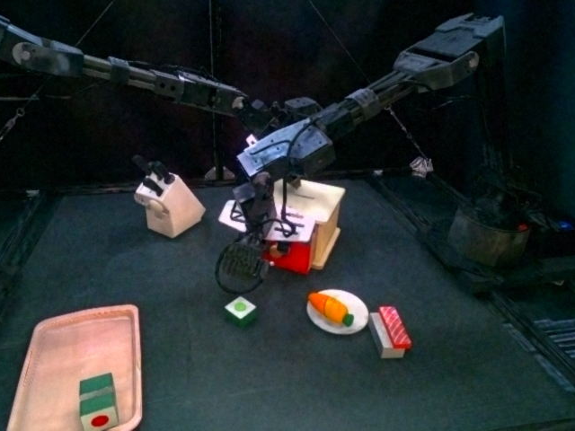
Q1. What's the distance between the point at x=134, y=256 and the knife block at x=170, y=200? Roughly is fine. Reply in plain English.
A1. Estimated: 0.13 m.

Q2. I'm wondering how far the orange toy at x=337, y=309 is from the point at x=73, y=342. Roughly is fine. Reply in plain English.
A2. About 0.40 m, straight-line.

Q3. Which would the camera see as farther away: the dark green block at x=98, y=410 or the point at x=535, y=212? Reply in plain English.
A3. I think the point at x=535, y=212.

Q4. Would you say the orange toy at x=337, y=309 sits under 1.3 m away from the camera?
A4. Yes.

